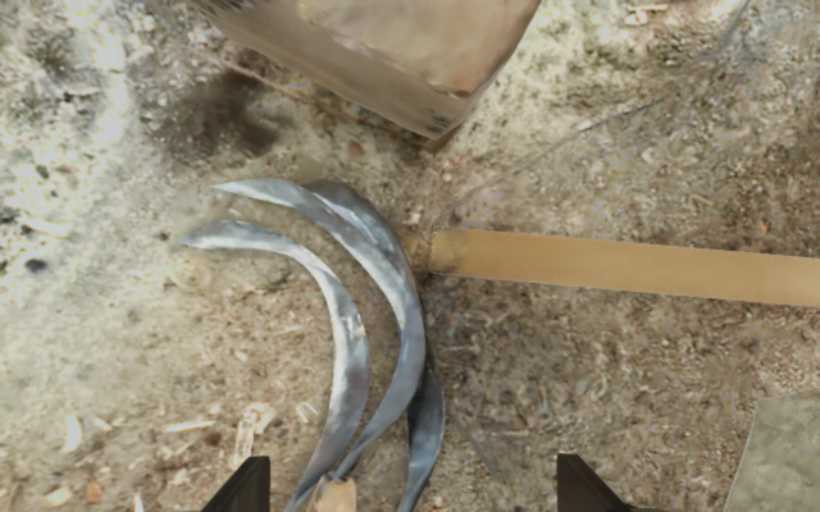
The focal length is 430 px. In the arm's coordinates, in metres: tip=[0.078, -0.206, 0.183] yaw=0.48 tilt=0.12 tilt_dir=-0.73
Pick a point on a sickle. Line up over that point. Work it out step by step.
Sickle: pixel (342, 305)
Where the gripper would land: (400, 325)
Error right in the picture ≈ -0.050 m
Error up in the picture ≈ 0.017 m
Picture right, in the arm's axes = (cos(yaw), sin(yaw)) = (cos(0.48), sin(0.48)) = (0.887, 0.462)
Picture up, in the arm's axes = (-sin(yaw), cos(yaw)) = (-0.462, 0.887)
Move = error right × picture right + error up × picture up = -0.050 × (0.887, 0.462) + 0.017 × (-0.462, 0.887) = (-0.052, -0.008) m
Goal = tip + move = (0.078, -0.206) + (-0.052, -0.008) = (0.026, -0.214) m
Length of the move = √((-0.052)² + (-0.008)²) = 0.053 m
Lined up already (within 0.02 m)? 0.053 ≥ 0.02, so no
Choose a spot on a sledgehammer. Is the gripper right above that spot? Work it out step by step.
Sledgehammer: pixel (668, 272)
Where the gripper would land: (400, 325)
Error right in the picture ≈ 0.207 m
Error up in the picture ≈ 0.048 m
Picture right, in the arm's axes = (cos(yaw), sin(yaw)) = (cos(0.48), sin(0.48)) = (0.887, 0.462)
Picture up, in the arm's axes = (-sin(yaw), cos(yaw)) = (-0.462, 0.887)
Move = error right × picture right + error up × picture up = 0.207 × (0.887, 0.462) + 0.048 × (-0.462, 0.887) = (0.161, 0.138) m
Goal = tip + move = (0.078, -0.206) + (0.161, 0.138) = (0.239, -0.068) m
Length of the move = √(0.161² + 0.138²) = 0.212 m
Lined up (within 0.02 m)? 0.212 ≥ 0.02, so no
